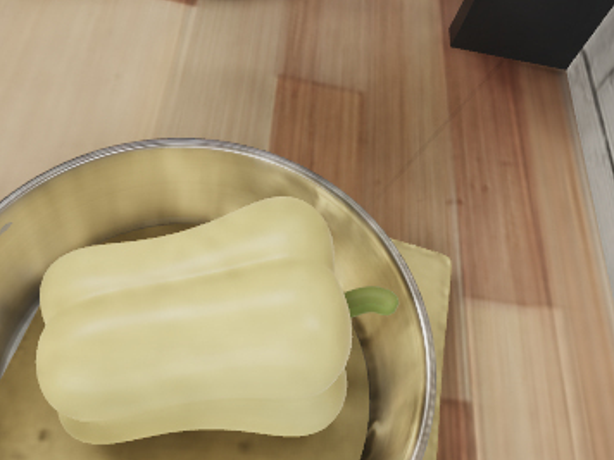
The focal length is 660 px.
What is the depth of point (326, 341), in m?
0.119
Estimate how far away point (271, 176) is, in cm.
16.2
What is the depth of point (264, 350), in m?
0.118
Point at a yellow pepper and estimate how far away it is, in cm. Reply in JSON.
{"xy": [114, 331], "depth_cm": 11.8}
